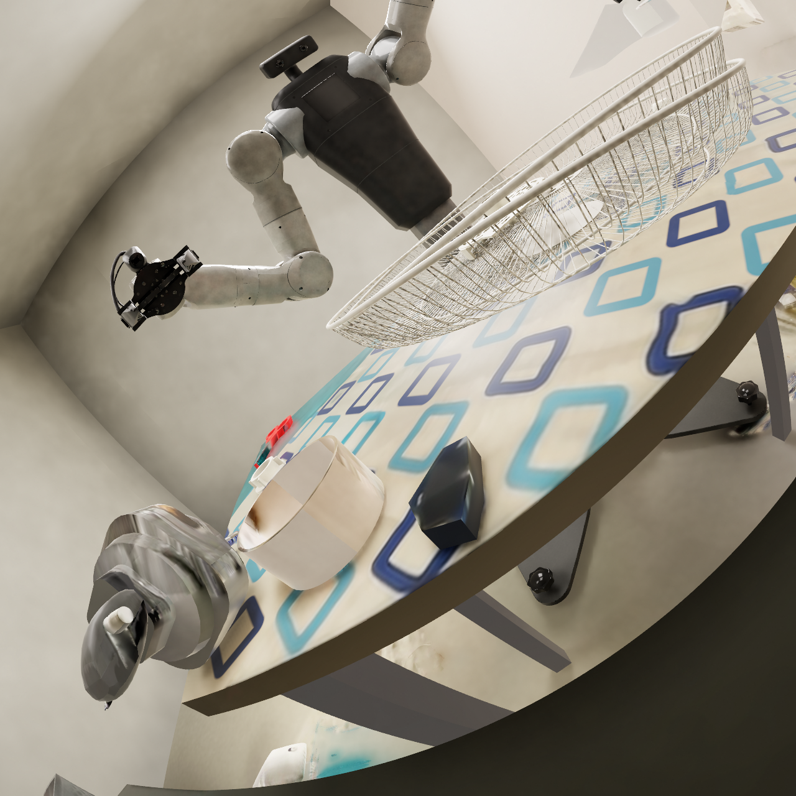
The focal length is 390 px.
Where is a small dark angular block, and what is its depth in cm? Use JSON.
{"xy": [451, 472], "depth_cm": 14.7}
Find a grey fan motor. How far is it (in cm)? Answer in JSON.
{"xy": [178, 614], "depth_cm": 15.3}
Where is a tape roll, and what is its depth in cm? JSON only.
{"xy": [310, 513], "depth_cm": 16.2}
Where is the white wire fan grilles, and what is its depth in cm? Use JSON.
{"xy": [623, 141], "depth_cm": 10.4}
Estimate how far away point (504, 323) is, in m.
0.26
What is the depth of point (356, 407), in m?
0.35
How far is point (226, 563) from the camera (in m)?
0.18
